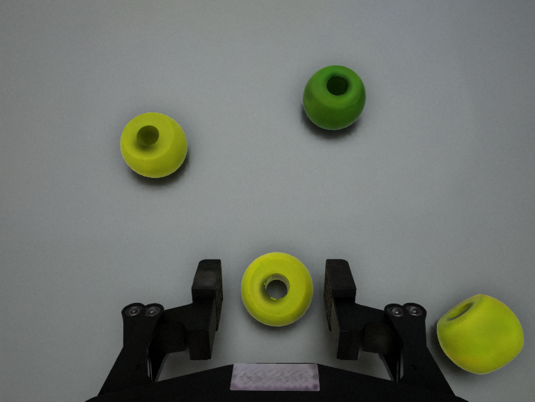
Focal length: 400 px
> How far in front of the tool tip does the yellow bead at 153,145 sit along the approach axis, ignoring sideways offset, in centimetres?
approx. 4 centimetres
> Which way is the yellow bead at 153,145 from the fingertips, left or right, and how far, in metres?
0.05 metres left
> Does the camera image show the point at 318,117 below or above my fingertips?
above
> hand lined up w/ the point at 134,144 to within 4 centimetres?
no
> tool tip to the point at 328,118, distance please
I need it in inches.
approx. 3 inches
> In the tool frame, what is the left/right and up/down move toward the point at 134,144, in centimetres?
6 centimetres left and 4 centimetres up
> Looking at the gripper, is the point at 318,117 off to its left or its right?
right
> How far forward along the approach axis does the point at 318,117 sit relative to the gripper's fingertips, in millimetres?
approx. 54 millimetres
